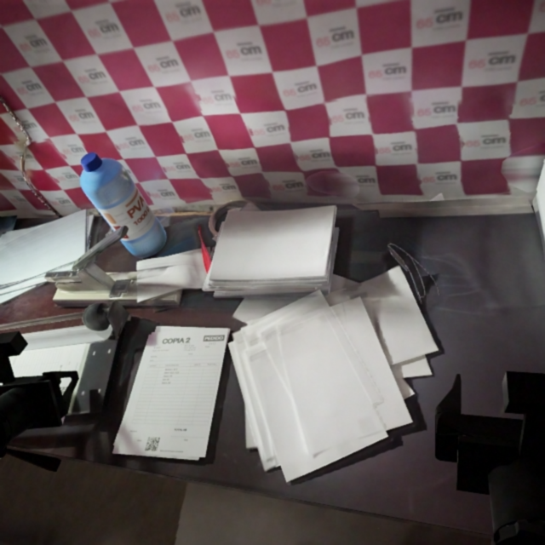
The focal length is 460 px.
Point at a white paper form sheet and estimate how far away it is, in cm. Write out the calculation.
Position in the image: (187, 378)
Endpoints: (161, 455), (184, 330)
Size in pixels = sqrt((184 - 161)**2 + (455 - 330)**2) = 127 px
True size ~ 19.6 cm
Distance = focal length * true size / size in pixels = 460 * 19.6 / 127 = 71.0 cm
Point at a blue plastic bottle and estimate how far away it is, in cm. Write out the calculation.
Position in the image: (109, 196)
Endpoints: (106, 220), (142, 196)
Size in pixels = sqrt((142 - 106)**2 + (220 - 196)**2) = 43 px
True size ~ 7.4 cm
Distance = focal length * true size / size in pixels = 460 * 7.4 / 43 = 79.2 cm
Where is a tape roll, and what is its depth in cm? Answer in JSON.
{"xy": [239, 203], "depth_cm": 90.4}
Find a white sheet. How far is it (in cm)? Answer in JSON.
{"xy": [399, 334], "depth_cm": 65.9}
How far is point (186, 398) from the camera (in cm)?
68.7
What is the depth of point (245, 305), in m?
0.766
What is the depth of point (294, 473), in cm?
58.7
